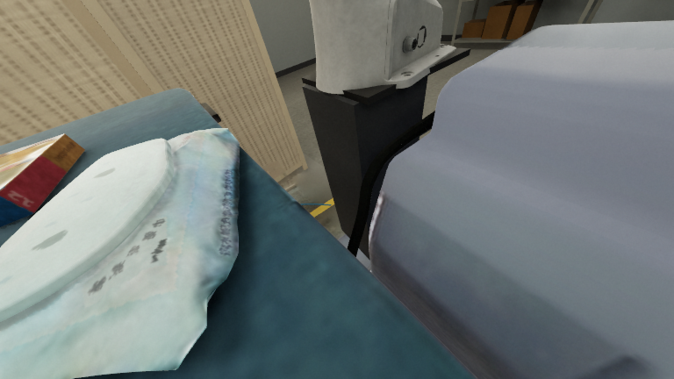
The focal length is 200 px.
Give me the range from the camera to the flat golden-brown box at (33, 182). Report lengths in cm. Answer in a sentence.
The camera is separated from the flat golden-brown box at (33, 182) by 20.1 centimeters.
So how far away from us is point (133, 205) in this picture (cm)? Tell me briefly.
The distance between the lens and point (133, 205) is 10.4 centimeters.
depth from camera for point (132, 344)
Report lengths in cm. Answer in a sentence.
Relative to the camera, point (132, 344) sits at a depth of 7.3 centimeters.
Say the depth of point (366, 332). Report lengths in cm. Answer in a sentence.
The distance between the camera and point (366, 332) comes out to 8.0 centimeters.
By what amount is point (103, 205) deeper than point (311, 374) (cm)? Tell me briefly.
The extra depth of point (103, 205) over point (311, 374) is 3.4 centimeters.
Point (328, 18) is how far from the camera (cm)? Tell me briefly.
The depth at point (328, 18) is 22.4 centimeters.
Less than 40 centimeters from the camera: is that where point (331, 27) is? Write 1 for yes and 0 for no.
1
